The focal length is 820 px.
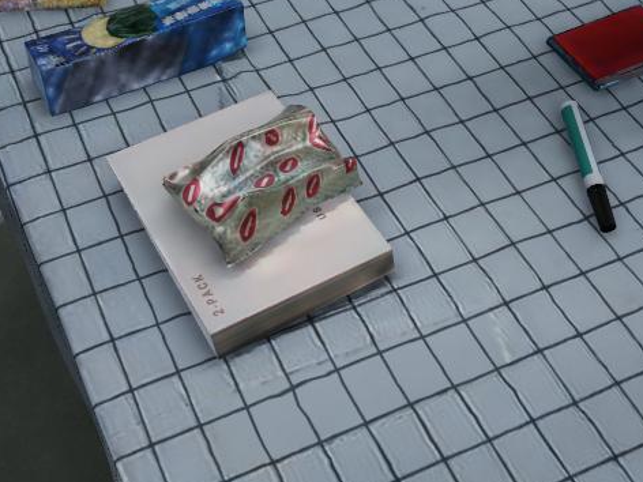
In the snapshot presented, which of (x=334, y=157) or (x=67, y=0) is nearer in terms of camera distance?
(x=334, y=157)

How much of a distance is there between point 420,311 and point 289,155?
0.167m

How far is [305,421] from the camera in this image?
2.018 feet

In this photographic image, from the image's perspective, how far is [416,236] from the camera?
72.1cm

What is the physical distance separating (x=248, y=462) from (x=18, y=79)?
461 millimetres

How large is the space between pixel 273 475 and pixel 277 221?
0.195 m

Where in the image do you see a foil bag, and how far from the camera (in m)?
[245, 181], 0.659 m

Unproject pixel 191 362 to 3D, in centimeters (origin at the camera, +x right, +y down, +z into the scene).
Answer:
(-10.2, 9.6, 63.6)

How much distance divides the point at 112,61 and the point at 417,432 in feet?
1.455

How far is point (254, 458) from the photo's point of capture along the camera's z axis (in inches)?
23.42

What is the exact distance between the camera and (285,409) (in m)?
0.619

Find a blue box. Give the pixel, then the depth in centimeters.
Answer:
(196, 18), 78.7 centimeters

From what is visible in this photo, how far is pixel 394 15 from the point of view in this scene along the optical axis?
893 millimetres

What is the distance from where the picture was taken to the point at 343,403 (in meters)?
0.626

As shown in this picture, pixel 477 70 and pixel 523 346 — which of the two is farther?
pixel 477 70

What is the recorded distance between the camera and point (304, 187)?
2.148ft

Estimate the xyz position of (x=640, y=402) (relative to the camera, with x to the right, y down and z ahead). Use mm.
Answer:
(243, 124, 644)

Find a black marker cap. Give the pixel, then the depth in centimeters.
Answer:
[605, 219], 72.9 centimeters

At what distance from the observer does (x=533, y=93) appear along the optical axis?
834mm

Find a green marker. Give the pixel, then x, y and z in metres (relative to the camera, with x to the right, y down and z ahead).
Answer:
(590,174), at (0.239, -0.058, 0.757)

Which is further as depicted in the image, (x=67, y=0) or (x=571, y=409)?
(x=67, y=0)
